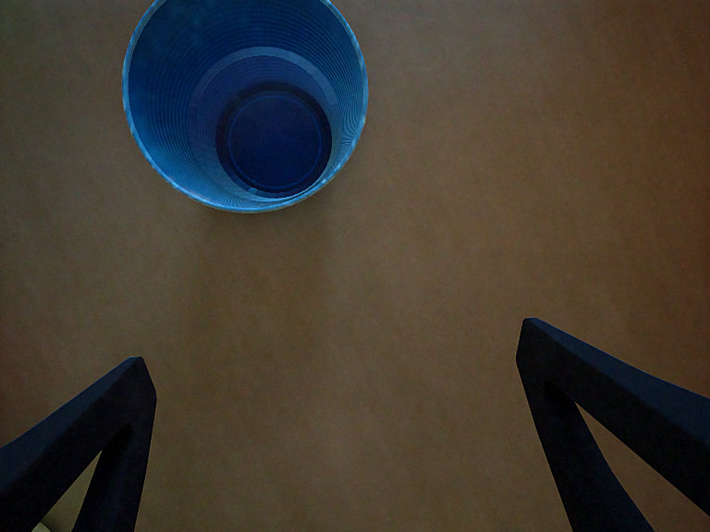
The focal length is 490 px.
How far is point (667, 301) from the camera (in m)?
0.248
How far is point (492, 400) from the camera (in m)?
0.245
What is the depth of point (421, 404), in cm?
24.3
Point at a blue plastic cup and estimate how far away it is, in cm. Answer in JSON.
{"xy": [261, 85], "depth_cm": 19.4}
